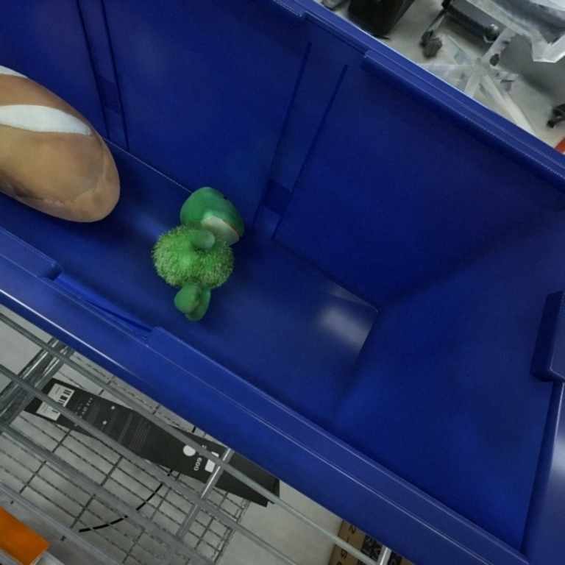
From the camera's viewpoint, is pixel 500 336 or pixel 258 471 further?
pixel 258 471

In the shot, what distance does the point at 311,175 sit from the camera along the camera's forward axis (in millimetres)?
174

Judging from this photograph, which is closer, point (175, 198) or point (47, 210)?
point (47, 210)

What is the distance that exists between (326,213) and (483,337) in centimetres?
10.1

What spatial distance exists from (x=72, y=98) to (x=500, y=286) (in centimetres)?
27.0

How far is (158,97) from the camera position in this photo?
18.4 centimetres

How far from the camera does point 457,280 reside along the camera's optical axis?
0.17 meters

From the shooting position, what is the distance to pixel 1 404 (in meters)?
0.18

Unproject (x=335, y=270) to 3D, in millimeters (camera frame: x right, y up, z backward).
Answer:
(35, 8, -224)

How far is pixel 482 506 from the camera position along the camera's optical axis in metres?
0.09

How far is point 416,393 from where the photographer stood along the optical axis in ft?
0.47

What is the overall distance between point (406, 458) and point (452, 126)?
0.405ft

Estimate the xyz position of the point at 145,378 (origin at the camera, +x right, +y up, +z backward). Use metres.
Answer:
(-0.028, -0.020, -0.069)

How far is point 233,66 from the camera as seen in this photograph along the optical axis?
14.8cm

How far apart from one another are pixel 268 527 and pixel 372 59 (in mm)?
937

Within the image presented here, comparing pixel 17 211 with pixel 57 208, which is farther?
pixel 17 211

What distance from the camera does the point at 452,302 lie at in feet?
0.52

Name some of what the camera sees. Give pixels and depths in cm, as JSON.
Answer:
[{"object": "green toy", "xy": [217, 221], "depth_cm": 19.2}]
